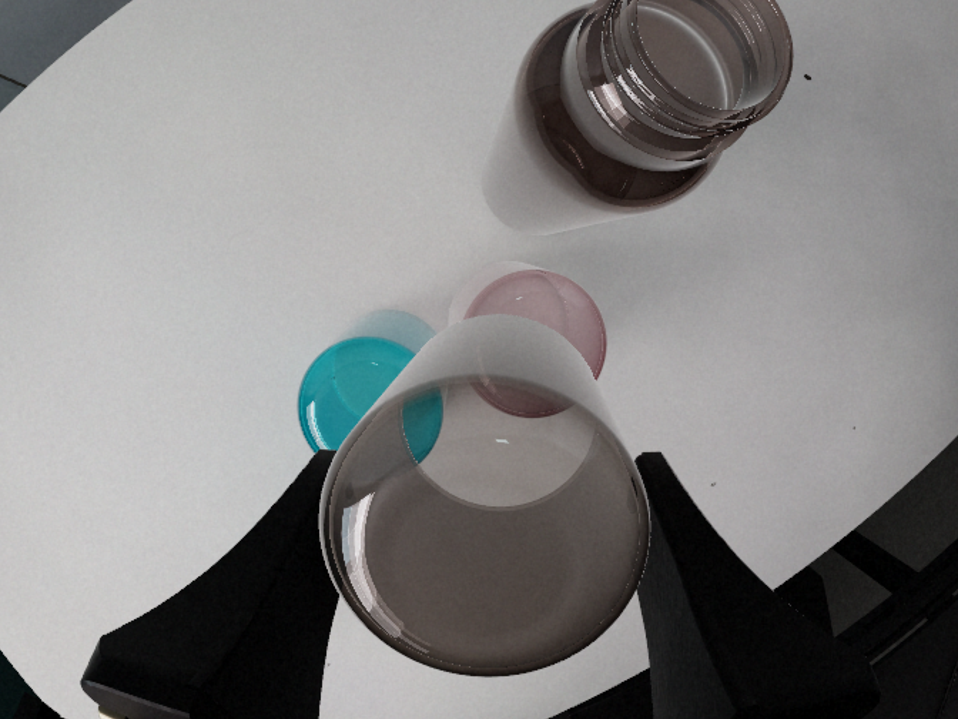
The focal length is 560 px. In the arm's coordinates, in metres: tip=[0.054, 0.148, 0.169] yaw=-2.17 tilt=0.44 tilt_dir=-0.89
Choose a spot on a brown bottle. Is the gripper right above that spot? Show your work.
Brown bottle: pixel (578, 114)
Going straight down, the gripper lands at: (467, 380)
Error right in the image ≈ 0.022 m
Error up in the image ≈ 0.085 m
Image right, in the arm's axes = (cos(yaw), sin(yaw)) = (cos(-2.17), sin(-2.17)) = (-0.564, -0.826)
Image up, in the arm's axes = (-sin(yaw), cos(yaw)) = (0.826, -0.564)
Move = error right × image right + error up × image up = 0.022 × (-0.564, -0.826) + 0.085 × (0.826, -0.564) = (0.058, -0.066) m
Goal = tip + move = (0.054, 0.148) + (0.058, -0.066) = (0.112, 0.082) m
Length of the move = √(0.058² + (-0.066)²) = 0.088 m
Lined up (within 0.02 m)? 0.088 ≥ 0.02, so no
